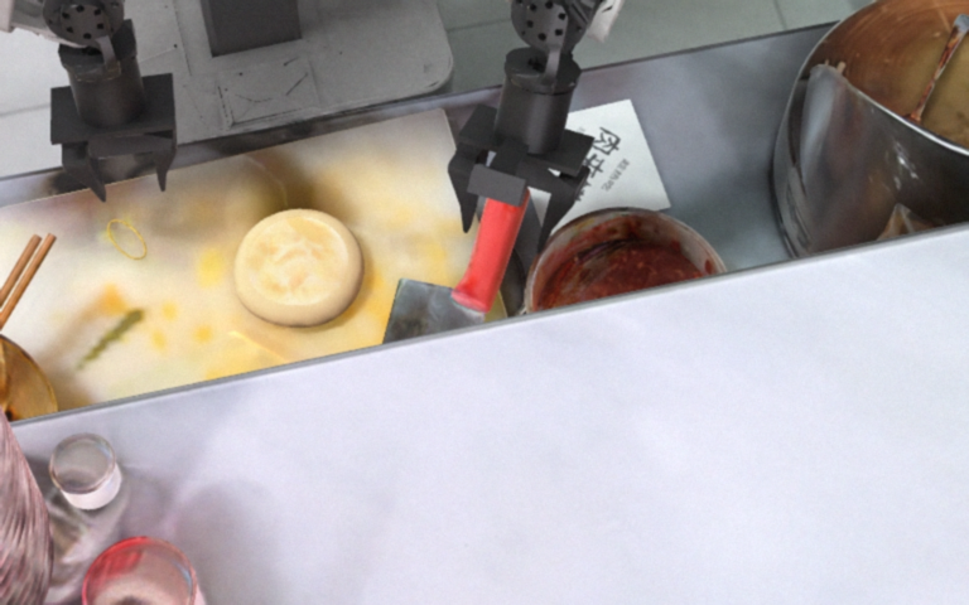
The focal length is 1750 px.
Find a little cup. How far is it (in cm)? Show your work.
Position in the image: (91, 474)
Edge pixels: (65, 438), (107, 502)
Size in pixels = √((107 - 65)² + (502 - 438)²) = 77 px
Physical size ≈ 5.0 cm
Depth = focal length · physical size / size in pixels = 1750 · 5.0 / 77 = 113.6 cm
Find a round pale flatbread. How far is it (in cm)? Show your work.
Position in the image: (323, 279)
Edge pixels: (233, 268), (364, 268)
Size in pixels = 364 - 233 = 131 px
Physical size ≈ 11.5 cm
Depth = focal length · physical size / size in pixels = 1750 · 11.5 / 131 = 153.6 cm
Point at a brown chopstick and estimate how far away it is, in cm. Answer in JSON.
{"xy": [3, 294], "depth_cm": 145.2}
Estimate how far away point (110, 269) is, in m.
1.559
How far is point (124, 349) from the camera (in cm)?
152.4
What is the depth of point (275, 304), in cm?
151.9
